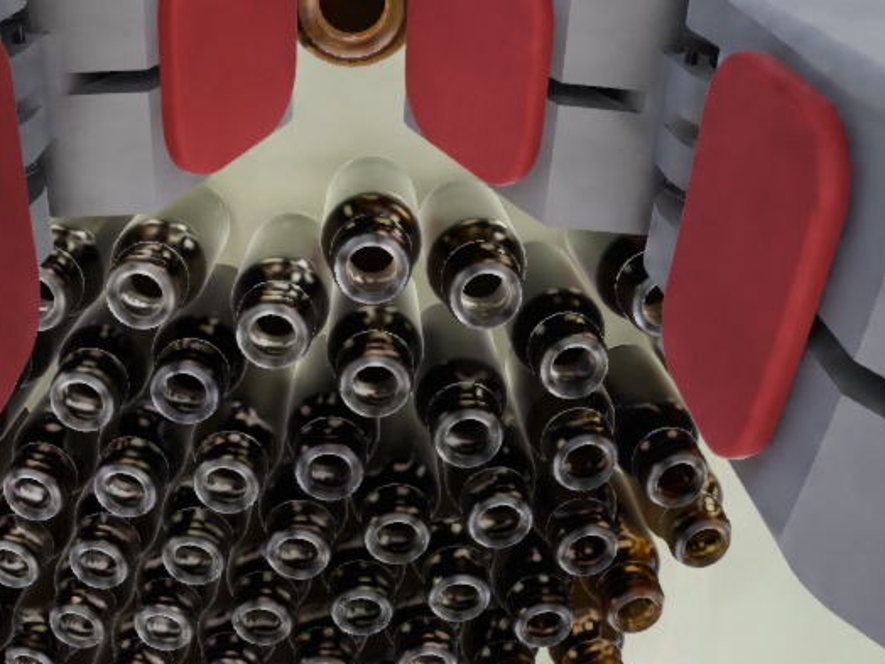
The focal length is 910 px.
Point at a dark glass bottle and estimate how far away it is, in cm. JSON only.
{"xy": [559, 340], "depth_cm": 19.3}
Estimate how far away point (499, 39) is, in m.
0.104
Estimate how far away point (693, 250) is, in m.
0.074
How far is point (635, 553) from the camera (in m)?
0.228
